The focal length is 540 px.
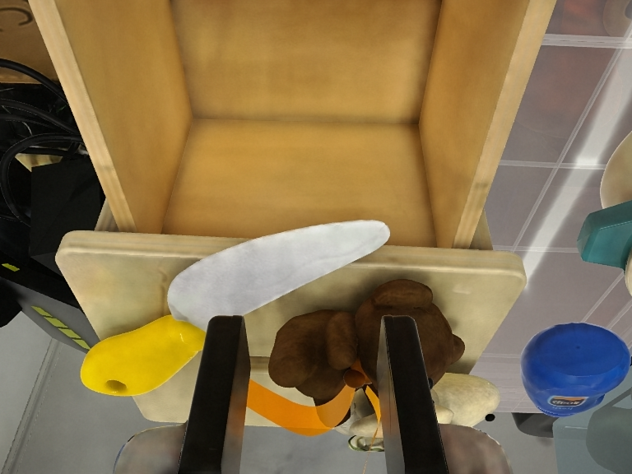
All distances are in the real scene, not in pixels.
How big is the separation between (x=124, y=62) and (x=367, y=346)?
4.31 inches

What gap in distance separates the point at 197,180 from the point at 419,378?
141mm

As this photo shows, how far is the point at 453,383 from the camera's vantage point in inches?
8.02

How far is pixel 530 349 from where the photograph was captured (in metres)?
0.391

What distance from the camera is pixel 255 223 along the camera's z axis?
0.203 metres

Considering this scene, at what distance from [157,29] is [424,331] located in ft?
0.445

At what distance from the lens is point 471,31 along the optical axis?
0.522ft

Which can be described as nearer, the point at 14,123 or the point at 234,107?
the point at 234,107

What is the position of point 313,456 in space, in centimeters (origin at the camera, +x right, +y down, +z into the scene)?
(-0.6, 49.4, 122.4)

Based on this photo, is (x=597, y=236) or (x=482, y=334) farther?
(x=597, y=236)

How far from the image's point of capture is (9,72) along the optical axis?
41.8 centimetres

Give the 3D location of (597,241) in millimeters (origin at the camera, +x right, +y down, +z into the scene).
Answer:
(126, 2, 244)

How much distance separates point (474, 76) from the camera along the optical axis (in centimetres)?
15.4

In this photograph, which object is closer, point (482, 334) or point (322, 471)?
point (482, 334)

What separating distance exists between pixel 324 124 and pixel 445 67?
6.6 centimetres

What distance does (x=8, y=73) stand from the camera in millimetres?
417

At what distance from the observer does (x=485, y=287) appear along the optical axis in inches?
6.86
